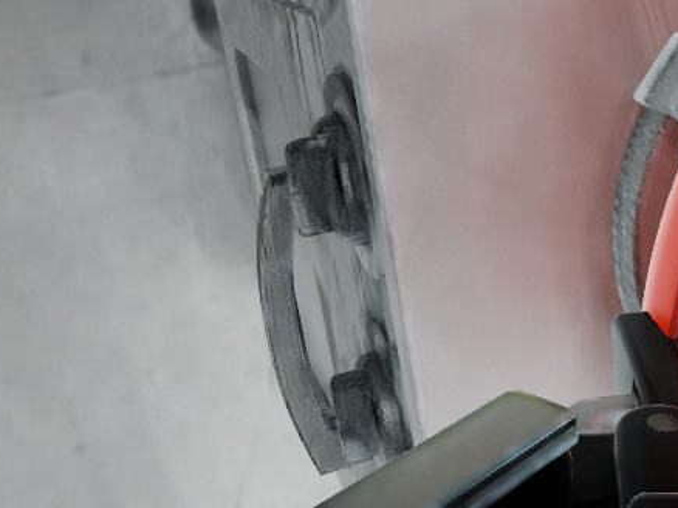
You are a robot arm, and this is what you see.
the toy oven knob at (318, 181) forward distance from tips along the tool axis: 0.11 m
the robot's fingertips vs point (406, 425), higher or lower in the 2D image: higher
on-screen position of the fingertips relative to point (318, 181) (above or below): below
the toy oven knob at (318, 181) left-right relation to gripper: left
